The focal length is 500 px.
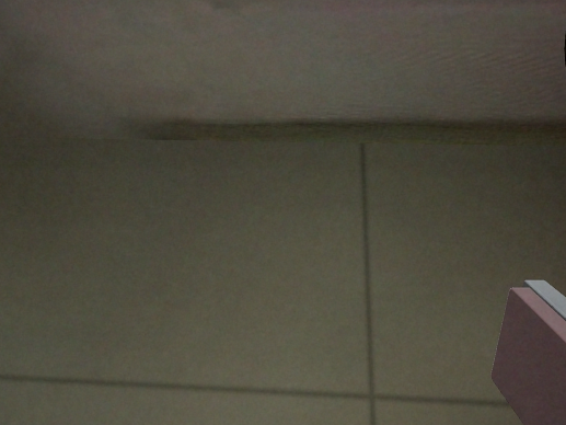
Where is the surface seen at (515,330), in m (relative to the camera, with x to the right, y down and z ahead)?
(0.038, 0.020, 0.089)

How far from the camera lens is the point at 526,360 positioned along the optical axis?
86 millimetres

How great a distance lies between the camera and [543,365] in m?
0.08

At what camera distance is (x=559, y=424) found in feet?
0.26

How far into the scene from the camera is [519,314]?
0.09m

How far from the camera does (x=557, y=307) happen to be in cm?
8.4

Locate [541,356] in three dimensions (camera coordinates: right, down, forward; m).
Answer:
(0.039, 0.022, 0.082)

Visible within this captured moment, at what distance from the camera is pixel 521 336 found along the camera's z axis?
0.09 metres

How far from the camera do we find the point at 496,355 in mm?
95

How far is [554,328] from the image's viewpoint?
79mm

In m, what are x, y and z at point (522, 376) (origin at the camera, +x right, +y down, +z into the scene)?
(0.039, 0.027, 0.087)

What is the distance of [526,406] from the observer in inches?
3.41
